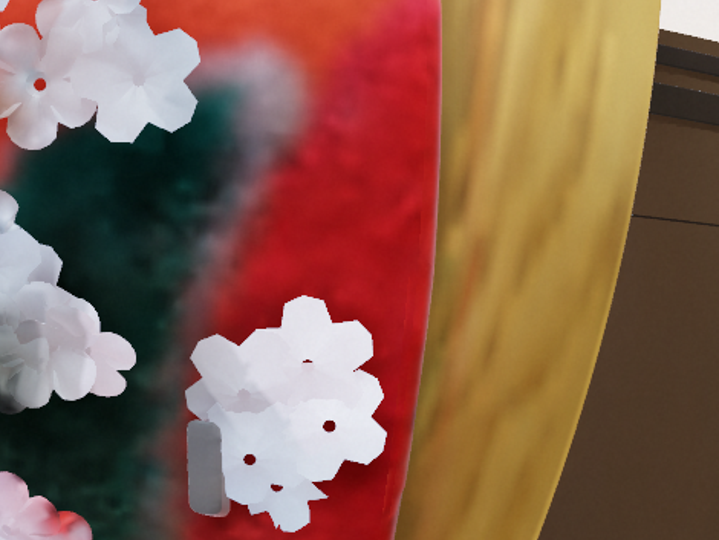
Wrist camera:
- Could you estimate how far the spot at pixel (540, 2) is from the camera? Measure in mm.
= 134
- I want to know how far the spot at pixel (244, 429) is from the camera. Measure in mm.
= 118
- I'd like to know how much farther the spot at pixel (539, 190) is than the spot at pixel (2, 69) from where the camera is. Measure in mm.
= 36
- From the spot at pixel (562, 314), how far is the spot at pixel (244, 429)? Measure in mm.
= 70
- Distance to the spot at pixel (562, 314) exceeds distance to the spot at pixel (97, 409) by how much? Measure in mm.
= 23
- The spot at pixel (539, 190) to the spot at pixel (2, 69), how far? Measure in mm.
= 105
